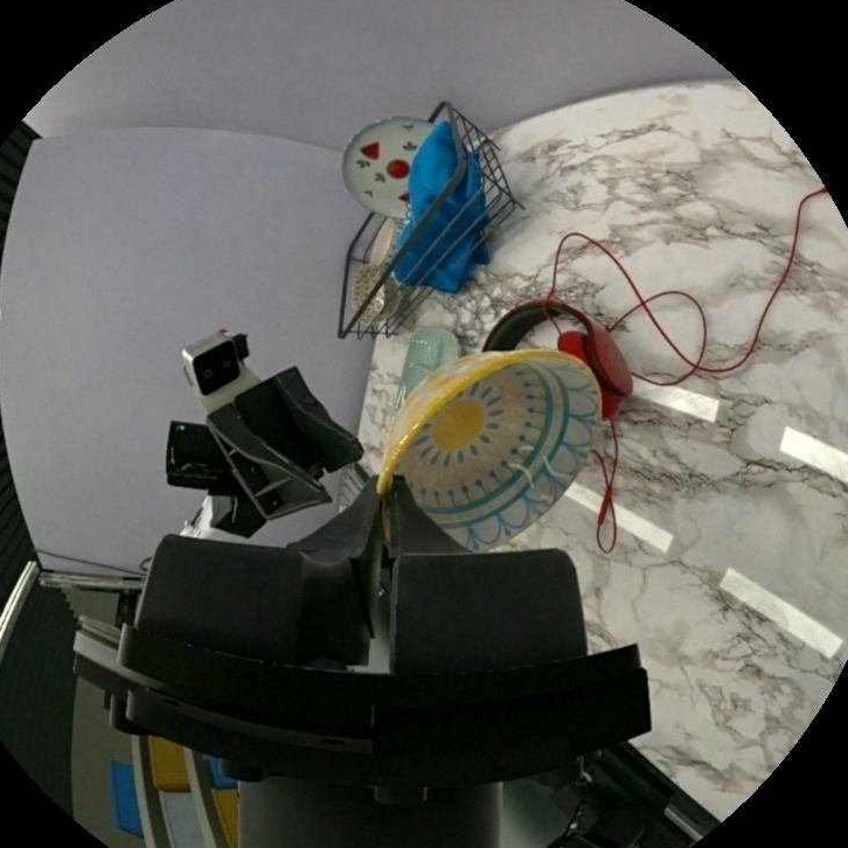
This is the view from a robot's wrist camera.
the dark wire dish rack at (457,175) offset from gripper (L/R):
Right: 61 mm.
jaw tips to the dark wire dish rack forward along the gripper's pointing direction:
307 mm.
